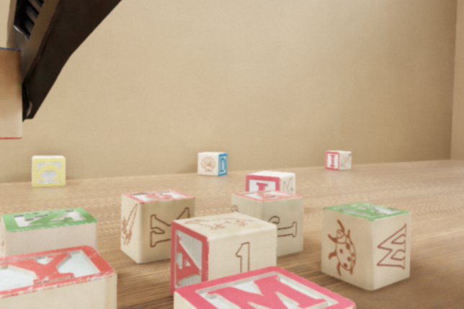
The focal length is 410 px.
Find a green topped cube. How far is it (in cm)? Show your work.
Location: (355, 257)
Endpoints: (322, 245), (410, 248)
Span in pixels = sqrt((410 - 322)^2 + (248 - 245)^2) = 88 px
Physical span: about 4.0 cm
Depth = focal length * physical span / span in pixels = 410 * 4.0 / 88 = 18.6 cm
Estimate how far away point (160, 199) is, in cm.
20.8
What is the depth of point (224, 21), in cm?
60.4
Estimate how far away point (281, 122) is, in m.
0.670
